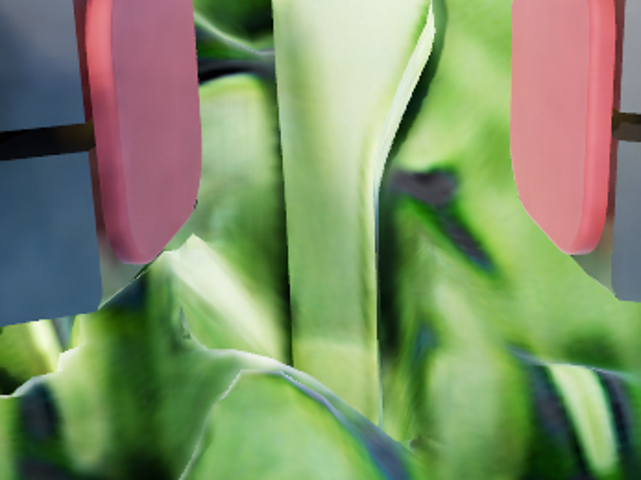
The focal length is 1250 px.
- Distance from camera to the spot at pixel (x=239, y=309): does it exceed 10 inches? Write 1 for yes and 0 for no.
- 0
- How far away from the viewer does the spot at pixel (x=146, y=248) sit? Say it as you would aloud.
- five inches
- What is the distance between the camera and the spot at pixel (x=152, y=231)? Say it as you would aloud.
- five inches
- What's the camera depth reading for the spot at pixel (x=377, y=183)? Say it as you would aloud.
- seven inches
